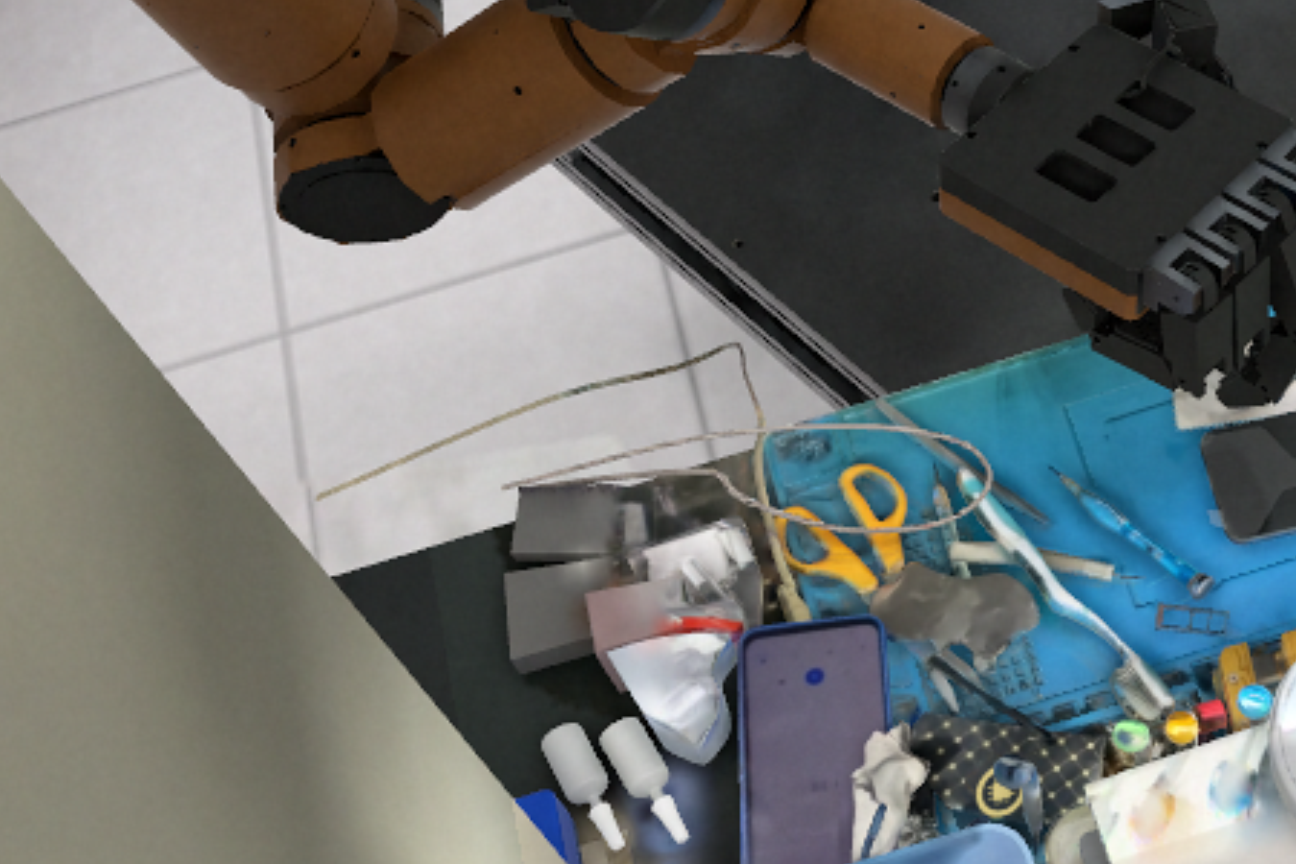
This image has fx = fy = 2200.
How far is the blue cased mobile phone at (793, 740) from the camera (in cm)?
117.0
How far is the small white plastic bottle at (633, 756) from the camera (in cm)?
118.7
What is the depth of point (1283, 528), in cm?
120.5
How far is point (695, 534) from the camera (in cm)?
125.0
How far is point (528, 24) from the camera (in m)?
1.098
